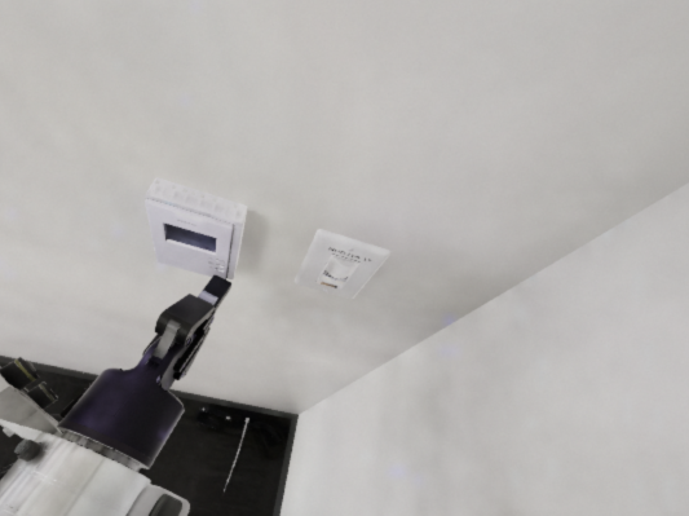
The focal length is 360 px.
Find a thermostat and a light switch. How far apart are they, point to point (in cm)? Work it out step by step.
Thermostat: at (177, 215), depth ~ 31.7 cm
Light switch: at (357, 261), depth ~ 37.7 cm
Gap in the image plane ~ 16.6 cm
Depth gap = 37.7 - 31.7 = 6.0 cm
Straight-line distance = sqrt(gap in the image plane**2 + depth gap**2) = sqrt(16.6**2 + 6.0**2) = 17.7 cm
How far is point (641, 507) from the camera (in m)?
0.222
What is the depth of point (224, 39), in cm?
20.9
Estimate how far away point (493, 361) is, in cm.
38.8
